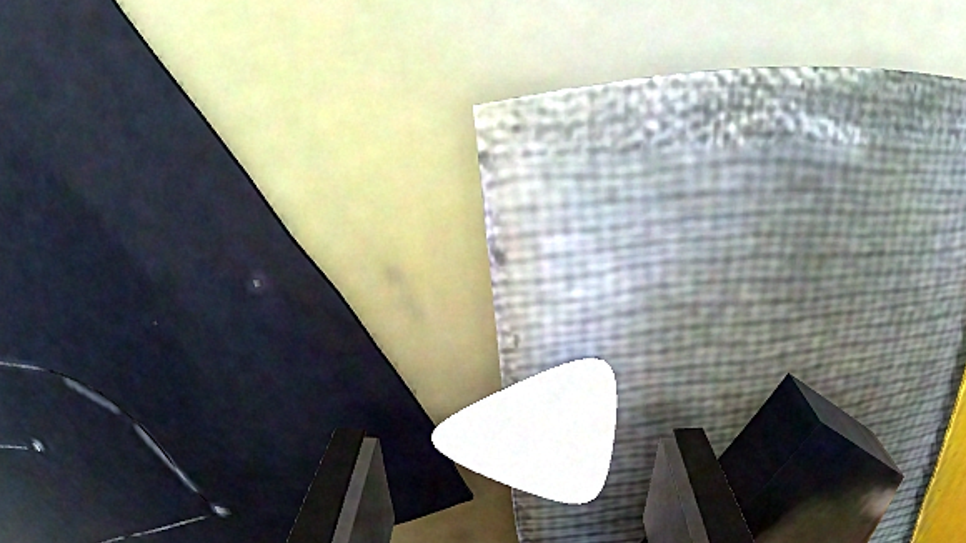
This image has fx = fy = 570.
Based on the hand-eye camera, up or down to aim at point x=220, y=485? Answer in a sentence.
To point straight at point x=220, y=485, the robot's hand shifts in its camera picture down.
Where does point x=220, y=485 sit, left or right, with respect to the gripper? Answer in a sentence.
Horizontally, point x=220, y=485 is offset from the gripper to the left.
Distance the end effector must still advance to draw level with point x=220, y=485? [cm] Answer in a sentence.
Moving straight along its axis, the tool tip reaches the level of point x=220, y=485 after 2.1 centimeters.
